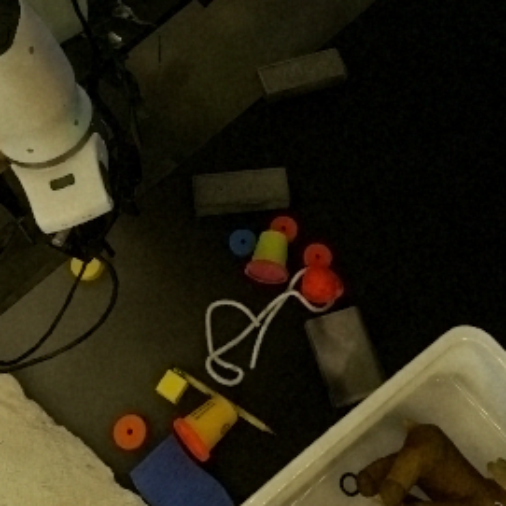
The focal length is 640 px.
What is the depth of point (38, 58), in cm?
46.4
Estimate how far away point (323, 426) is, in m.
0.725
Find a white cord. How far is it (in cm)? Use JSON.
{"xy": [208, 323], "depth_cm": 77.2}
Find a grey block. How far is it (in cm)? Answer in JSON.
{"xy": [228, 189], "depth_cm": 83.5}
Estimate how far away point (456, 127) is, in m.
0.917
